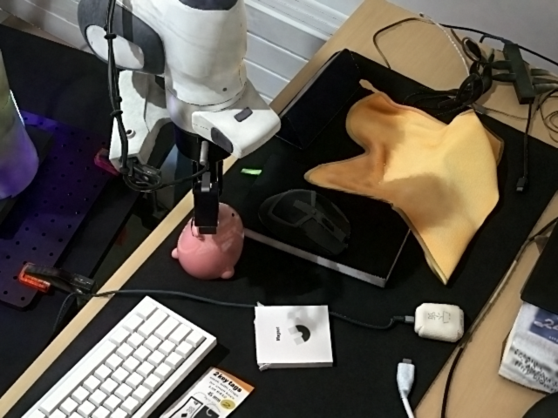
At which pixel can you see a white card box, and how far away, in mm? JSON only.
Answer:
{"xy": [292, 329], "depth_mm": 1347}

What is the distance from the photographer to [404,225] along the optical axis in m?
1.45

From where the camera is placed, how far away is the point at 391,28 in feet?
5.63

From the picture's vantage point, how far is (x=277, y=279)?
4.616 feet

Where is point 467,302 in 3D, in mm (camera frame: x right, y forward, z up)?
(244, 1395, -121)

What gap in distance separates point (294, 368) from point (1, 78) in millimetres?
509

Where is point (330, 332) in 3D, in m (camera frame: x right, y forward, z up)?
(0.065, 1.360, -0.156)

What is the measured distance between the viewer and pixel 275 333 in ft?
4.40

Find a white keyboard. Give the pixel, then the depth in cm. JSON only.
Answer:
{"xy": [139, 361], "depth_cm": 128.8}

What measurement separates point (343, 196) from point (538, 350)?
0.34 metres

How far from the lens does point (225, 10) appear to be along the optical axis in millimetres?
1051

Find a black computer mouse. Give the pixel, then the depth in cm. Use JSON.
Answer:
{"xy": [302, 227], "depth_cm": 139.4}

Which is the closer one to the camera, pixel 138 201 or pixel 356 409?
pixel 356 409

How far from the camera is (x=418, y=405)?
1306mm

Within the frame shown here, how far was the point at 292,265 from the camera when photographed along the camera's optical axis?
1.42 m

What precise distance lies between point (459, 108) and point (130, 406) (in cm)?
68.1

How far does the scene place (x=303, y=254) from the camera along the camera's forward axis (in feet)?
4.67

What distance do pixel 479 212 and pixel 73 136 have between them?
593mm

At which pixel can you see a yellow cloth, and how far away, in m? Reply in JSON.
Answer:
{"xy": [414, 176], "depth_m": 1.486}

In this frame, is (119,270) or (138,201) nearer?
(119,270)

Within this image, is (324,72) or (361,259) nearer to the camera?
(361,259)
